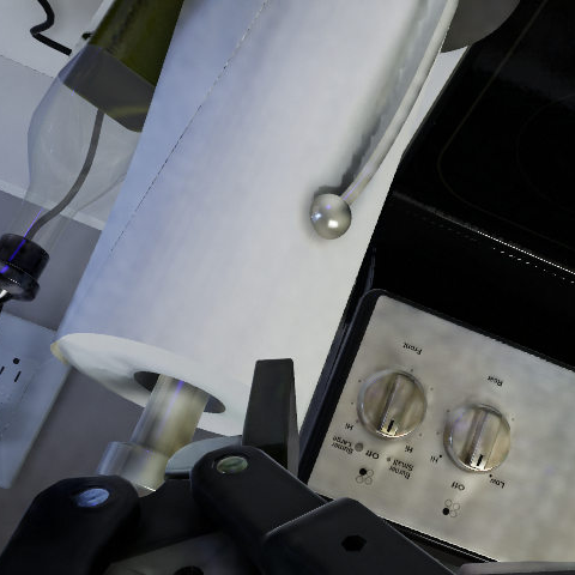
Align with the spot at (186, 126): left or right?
Left
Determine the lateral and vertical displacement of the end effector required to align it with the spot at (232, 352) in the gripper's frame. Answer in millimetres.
Left by 67 mm, down by 43 mm
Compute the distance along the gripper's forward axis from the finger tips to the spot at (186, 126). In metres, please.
~0.187 m
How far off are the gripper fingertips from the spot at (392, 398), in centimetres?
~38.7 cm
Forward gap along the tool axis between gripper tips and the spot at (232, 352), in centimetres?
~10.9 cm
